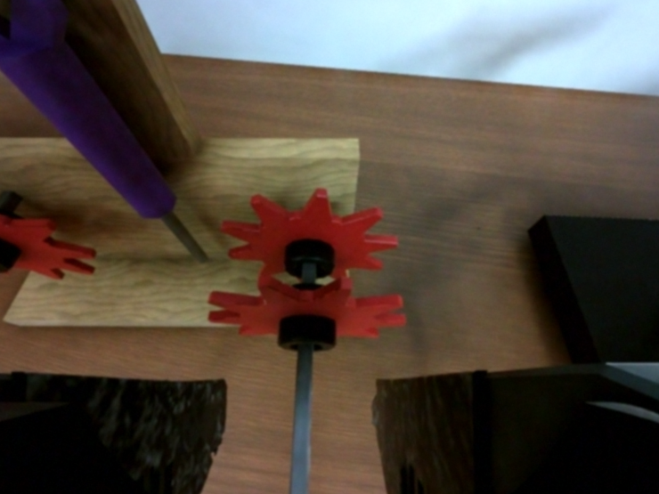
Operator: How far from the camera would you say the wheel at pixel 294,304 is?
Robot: approx. 4.0 in
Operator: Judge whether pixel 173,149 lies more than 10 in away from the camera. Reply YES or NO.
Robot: NO
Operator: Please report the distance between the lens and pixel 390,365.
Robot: approx. 7.1 in
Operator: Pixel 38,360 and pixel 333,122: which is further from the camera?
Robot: pixel 333,122
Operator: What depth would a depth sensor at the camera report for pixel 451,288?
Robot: approx. 8.1 in
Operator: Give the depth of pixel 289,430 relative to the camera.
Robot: approx. 6.4 in
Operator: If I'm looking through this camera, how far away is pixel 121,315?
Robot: approx. 7.2 in
